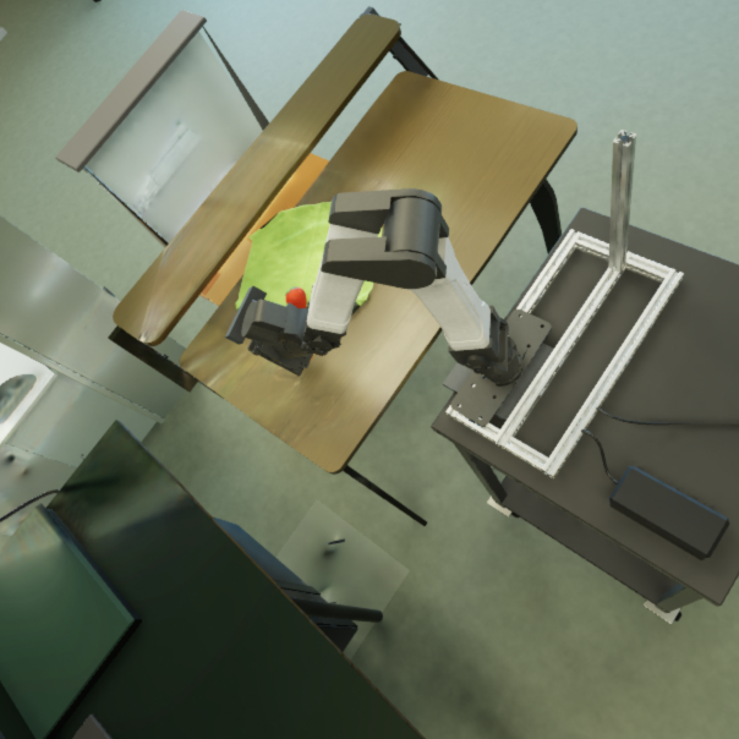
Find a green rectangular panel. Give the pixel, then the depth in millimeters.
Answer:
[63, 630], 1179 millimeters

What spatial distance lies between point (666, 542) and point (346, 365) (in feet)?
1.93

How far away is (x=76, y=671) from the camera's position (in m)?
1.14

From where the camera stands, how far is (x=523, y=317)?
3.330ft

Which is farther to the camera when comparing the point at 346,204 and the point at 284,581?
the point at 284,581

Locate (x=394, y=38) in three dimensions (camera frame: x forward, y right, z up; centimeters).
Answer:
(125.0, 5.0, 65.7)

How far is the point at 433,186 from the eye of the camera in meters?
1.23

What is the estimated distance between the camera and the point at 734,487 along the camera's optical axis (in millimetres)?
846

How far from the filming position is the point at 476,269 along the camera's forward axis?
3.709 feet

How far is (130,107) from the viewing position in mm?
1247

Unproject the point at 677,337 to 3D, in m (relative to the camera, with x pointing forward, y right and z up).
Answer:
(0.949, 0.469, 0.049)

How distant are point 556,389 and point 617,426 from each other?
4.18 inches

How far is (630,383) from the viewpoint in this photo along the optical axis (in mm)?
944

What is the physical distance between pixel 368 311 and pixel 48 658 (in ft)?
2.89

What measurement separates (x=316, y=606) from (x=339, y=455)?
381 millimetres

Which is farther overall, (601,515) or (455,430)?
(455,430)

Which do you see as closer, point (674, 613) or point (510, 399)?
point (510, 399)

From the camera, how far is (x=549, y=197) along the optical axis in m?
1.41
